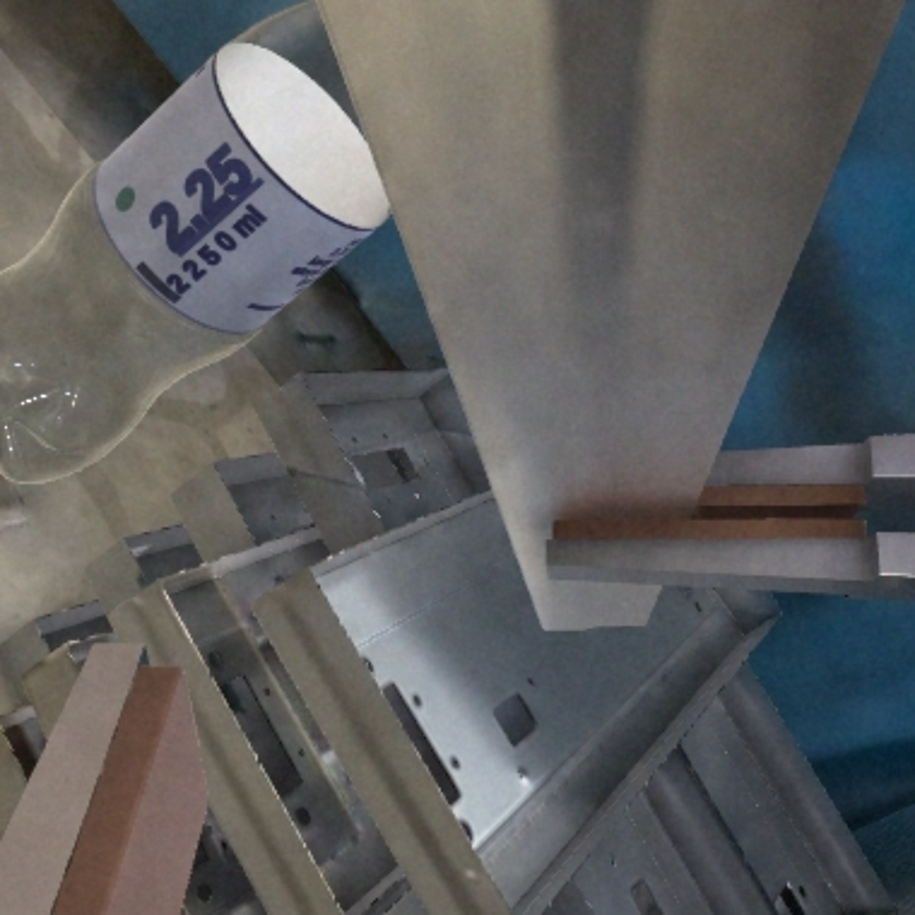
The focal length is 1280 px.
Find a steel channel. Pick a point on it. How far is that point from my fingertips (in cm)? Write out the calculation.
Where the fingertips would meet: pixel (566, 731), depth ≈ 9.6 cm
Steel channel: pixel (473, 622), depth ≈ 53.2 cm
Ahead = object depth - fingertip depth = 53.2 - 9.6 = 43.6 cm
Right of the fingertips ≈ -2.6 cm
Down from the fingertips ≈ 8.9 cm
Distance = √(ahead² + right² + down²) = √(43.6² + (-2.6)² + 8.9²) = 44.6 cm
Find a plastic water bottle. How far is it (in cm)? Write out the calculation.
Position in the image: (213, 169)
Edges: (86, 171), (240, 346)
Apparent size = √((240 - 86)² + (346 - 171)²) = 233 px
Physical size ≈ 10.7 cm
Distance from the camera = focal length × physical size / apparent size = 1280 × 10.7 / 233 = 58.8 cm
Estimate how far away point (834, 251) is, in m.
0.747
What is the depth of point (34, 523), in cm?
65.7
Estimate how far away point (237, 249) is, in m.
0.557
